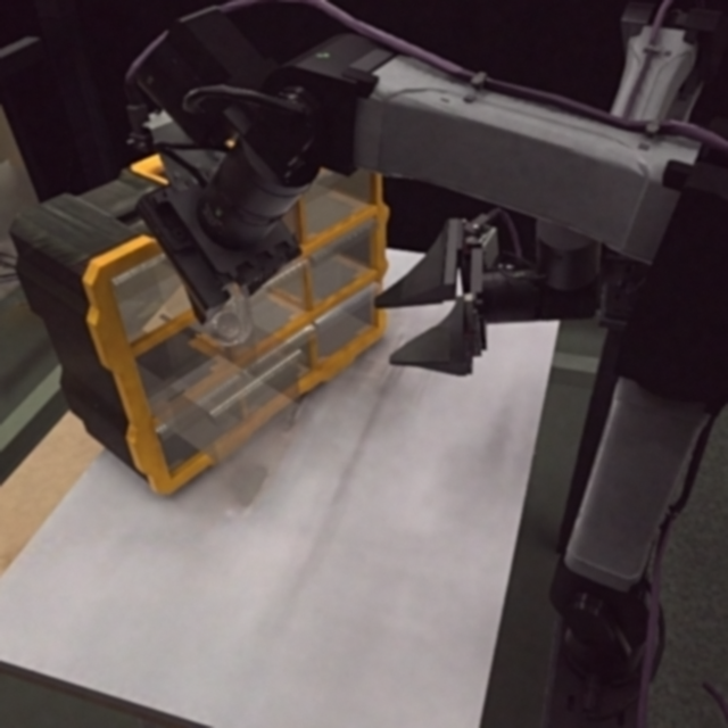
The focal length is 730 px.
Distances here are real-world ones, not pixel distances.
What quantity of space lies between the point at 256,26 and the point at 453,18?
47.1 centimetres

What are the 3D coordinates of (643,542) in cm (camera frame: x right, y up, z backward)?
(19.5, -12.4, -51.0)

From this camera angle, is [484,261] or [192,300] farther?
[484,261]

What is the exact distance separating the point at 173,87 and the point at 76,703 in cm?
121.4

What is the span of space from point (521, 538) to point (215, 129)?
1.27 meters

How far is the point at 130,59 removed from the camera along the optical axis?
1.90 m

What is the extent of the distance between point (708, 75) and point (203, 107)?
0.58m

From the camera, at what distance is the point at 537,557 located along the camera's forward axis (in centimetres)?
151.2

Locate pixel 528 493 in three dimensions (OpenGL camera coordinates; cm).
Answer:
(37.0, -29.1, -164.3)

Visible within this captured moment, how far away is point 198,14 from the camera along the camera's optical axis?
458 millimetres

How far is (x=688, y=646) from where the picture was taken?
1.35 meters

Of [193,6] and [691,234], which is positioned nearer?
[691,234]

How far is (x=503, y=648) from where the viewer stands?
4.469ft

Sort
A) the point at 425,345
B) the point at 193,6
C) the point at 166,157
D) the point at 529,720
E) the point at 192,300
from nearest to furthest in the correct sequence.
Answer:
the point at 166,157 → the point at 192,300 → the point at 425,345 → the point at 529,720 → the point at 193,6

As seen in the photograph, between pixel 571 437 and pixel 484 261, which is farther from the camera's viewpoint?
pixel 571 437

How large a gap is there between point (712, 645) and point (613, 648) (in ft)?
3.13

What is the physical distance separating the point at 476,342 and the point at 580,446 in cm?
66.4

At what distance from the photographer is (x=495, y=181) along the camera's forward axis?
1.328 ft

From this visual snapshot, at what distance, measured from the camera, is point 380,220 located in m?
0.92

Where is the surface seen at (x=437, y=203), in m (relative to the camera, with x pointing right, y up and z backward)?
(0.186, 0.407, -1.847)

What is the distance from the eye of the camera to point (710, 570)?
147.8cm

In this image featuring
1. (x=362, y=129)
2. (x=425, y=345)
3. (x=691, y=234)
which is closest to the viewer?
(x=691, y=234)

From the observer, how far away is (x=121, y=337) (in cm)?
67.9
